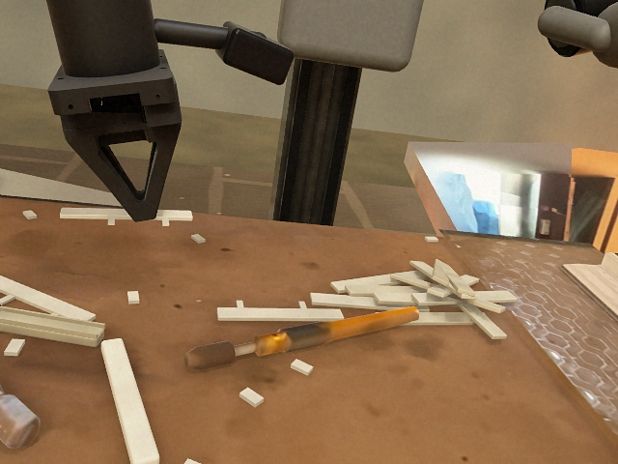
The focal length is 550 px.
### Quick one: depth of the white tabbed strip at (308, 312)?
0.374 m.

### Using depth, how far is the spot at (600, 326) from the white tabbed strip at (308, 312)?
0.228 m.

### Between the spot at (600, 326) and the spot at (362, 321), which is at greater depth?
The spot at (600, 326).

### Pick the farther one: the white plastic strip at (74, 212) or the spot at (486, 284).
The spot at (486, 284).

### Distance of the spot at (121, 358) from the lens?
0.296 m.

